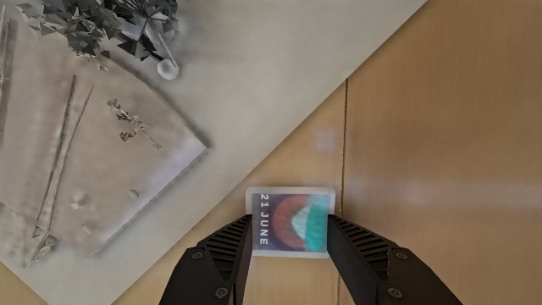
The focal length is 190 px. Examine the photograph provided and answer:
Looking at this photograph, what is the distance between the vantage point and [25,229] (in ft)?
0.450

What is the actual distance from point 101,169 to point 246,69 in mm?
118

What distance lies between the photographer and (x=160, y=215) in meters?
0.137

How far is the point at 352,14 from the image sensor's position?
0.122 meters

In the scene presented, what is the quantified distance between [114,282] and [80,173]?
86 mm

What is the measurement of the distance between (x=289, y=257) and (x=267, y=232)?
0.025 metres

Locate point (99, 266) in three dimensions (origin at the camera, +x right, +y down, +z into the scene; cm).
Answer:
(-12.7, 8.5, 14.1)

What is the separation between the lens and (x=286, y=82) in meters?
0.127

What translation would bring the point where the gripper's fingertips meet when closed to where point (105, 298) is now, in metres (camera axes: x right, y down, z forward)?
(-0.140, 0.054, 0.002)

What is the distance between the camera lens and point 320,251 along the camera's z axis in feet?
0.463

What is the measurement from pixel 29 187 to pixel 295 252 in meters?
0.189

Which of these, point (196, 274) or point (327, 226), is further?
point (327, 226)

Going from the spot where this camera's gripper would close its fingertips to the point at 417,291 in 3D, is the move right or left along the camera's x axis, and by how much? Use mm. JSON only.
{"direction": "right", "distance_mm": 41}

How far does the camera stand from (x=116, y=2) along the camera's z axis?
0.075 metres

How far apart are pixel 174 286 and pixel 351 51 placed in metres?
0.157

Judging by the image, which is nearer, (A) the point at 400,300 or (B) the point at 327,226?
(A) the point at 400,300

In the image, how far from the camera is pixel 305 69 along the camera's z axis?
126 millimetres

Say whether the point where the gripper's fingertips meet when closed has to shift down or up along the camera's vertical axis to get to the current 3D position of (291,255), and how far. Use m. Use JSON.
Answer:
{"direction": "down", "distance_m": 0.018}

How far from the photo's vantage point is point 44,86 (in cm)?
12.3

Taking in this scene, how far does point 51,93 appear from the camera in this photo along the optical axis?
0.124 metres

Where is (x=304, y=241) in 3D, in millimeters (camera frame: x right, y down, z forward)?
(25, 66, 141)

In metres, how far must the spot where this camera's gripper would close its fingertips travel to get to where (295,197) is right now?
0.026

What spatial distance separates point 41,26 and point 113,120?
0.206 ft

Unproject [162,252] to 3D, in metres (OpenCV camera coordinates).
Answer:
(-0.081, 0.074, 0.141)

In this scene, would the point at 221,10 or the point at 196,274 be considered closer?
the point at 196,274
